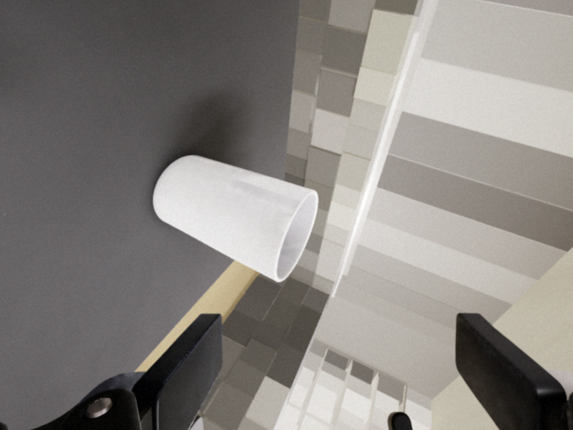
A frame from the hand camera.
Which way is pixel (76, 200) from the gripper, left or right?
Left.
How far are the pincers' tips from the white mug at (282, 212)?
102 mm.
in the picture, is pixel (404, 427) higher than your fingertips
No.
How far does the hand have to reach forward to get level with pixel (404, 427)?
266 mm.
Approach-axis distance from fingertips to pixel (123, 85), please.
68 mm.
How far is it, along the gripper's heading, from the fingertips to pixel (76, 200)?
62 mm.
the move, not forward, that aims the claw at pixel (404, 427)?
Right 110 mm, down 300 mm.
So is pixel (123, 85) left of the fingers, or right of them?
Left.
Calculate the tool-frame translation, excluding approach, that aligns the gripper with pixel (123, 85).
Left 137 mm, up 121 mm.
